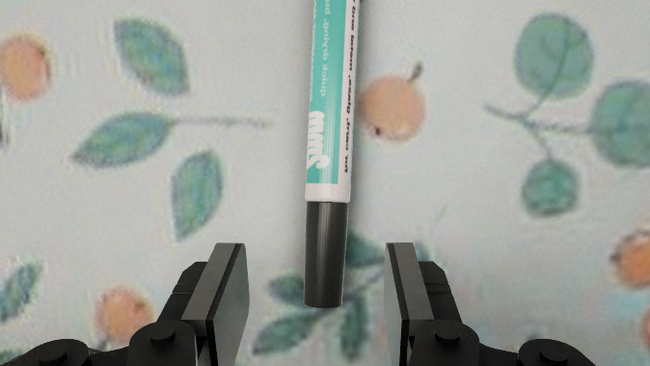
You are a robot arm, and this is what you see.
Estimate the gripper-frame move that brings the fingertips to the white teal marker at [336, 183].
0.5 cm right; 0.5 cm up; 5.8 cm forward

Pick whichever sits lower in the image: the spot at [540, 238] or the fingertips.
The fingertips

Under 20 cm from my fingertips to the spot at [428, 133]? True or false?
True

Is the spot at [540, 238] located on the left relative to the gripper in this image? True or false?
False

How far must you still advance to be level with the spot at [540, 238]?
About 6.5 cm

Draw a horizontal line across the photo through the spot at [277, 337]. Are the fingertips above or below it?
Above

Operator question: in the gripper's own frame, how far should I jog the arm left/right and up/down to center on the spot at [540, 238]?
8.2 cm right; 1.9 cm down

